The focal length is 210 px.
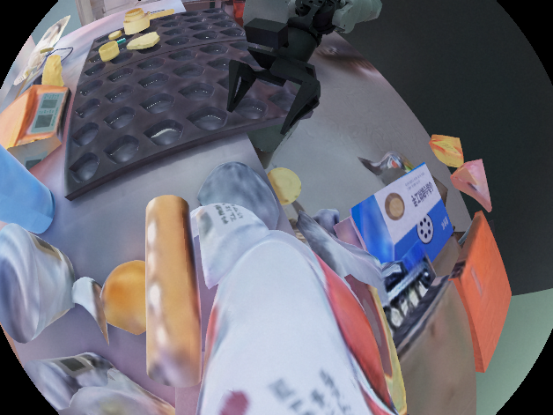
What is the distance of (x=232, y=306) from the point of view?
158 mm

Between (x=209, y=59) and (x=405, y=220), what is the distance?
77.7 centimetres

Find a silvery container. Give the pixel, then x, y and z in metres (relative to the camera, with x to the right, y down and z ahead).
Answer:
[57,291], at (-0.328, 0.126, 0.166)

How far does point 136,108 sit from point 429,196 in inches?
38.62

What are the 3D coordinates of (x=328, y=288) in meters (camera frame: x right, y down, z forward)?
(0.057, 0.088, 0.210)

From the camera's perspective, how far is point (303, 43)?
224mm

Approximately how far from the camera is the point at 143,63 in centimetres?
41.9

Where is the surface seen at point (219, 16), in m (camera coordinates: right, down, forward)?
(-0.243, -0.814, 0.594)

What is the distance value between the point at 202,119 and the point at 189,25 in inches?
20.62

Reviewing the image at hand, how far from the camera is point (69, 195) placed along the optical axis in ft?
0.882

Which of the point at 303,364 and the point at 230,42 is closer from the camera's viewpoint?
the point at 303,364

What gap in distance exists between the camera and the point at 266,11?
496 mm

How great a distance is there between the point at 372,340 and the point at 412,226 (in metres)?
0.511

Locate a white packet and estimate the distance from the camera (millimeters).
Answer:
(218, 255), 206 millimeters

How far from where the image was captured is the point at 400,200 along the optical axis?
23.79 inches

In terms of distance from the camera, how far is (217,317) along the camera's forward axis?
0.543ft

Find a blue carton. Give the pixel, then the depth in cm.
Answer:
[408,198], 61.8 cm

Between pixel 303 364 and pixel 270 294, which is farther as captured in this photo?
pixel 270 294

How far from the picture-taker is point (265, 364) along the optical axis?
0.344ft

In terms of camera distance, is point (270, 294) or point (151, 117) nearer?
point (270, 294)

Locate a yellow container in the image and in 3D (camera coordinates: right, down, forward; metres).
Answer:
(133, 20), at (-0.530, -0.688, 0.406)
